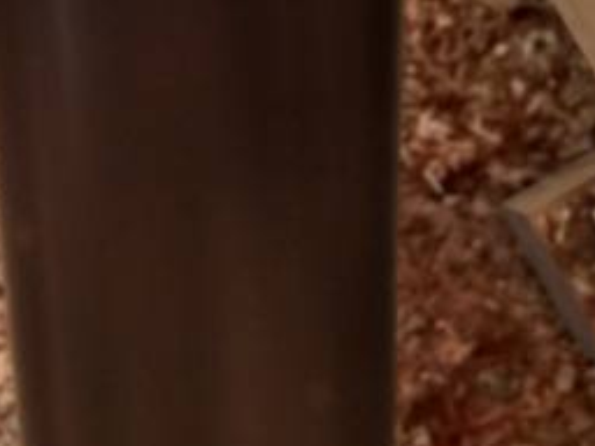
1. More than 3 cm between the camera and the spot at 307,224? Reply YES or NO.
YES.
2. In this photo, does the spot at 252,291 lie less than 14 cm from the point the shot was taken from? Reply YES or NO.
YES.
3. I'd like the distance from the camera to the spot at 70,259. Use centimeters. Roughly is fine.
6 cm.
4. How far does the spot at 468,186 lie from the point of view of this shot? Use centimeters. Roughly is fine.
43 cm.
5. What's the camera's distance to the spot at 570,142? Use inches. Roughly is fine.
17 in.
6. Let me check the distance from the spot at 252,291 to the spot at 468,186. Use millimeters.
379 mm.
